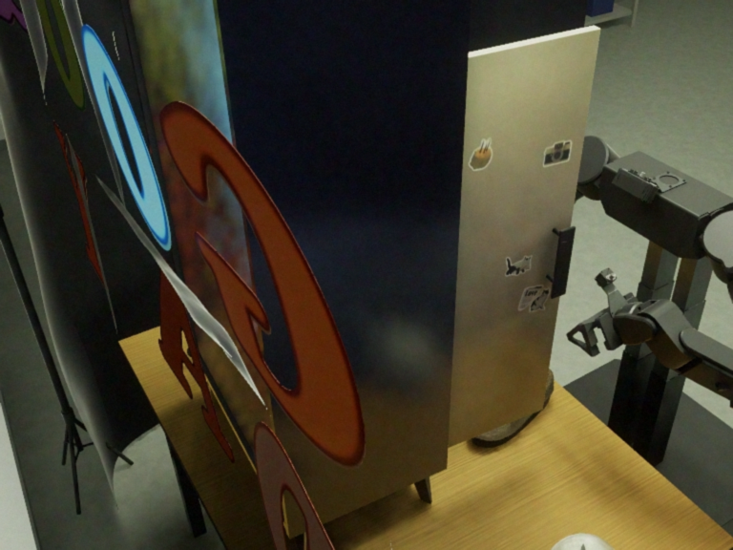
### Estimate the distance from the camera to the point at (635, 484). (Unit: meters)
1.59

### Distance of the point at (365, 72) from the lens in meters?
0.97

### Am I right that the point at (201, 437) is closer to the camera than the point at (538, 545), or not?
Nope.

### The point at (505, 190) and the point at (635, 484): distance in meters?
0.73

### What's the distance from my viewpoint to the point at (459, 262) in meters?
1.26

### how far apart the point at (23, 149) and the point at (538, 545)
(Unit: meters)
1.50

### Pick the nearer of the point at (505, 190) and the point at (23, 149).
point at (505, 190)

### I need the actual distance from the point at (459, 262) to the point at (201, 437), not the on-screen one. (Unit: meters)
0.77

